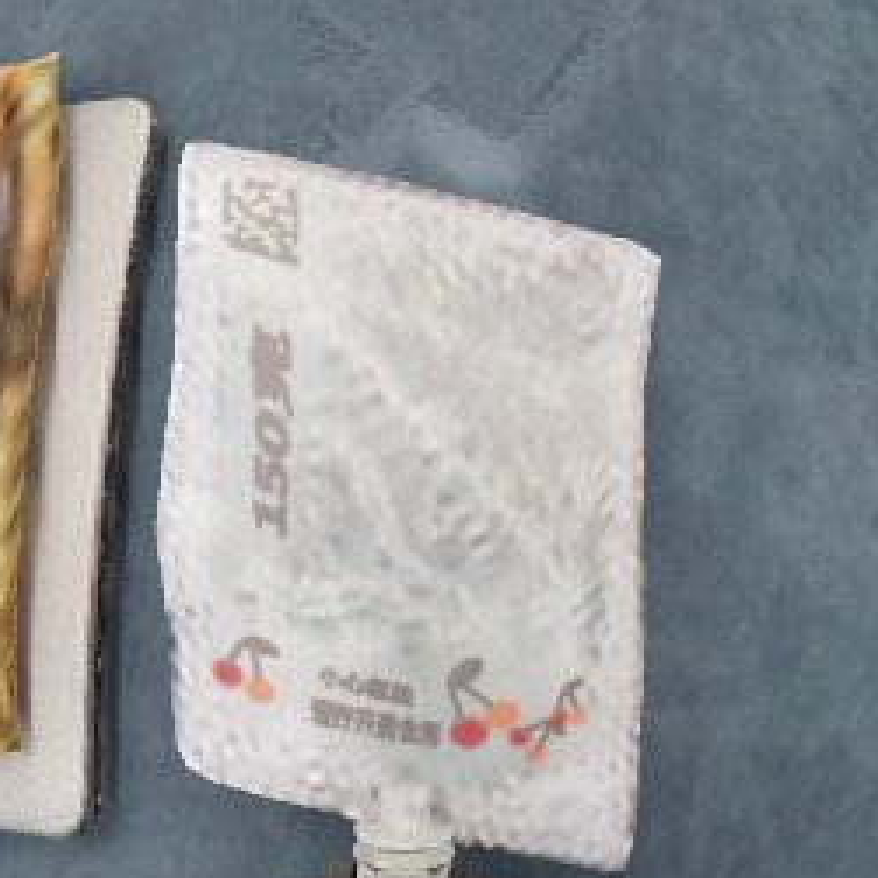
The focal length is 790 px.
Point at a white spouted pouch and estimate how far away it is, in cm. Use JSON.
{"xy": [372, 487], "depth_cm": 12.3}
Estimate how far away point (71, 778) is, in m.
0.184
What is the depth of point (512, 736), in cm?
13.2
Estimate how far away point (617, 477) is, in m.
0.133
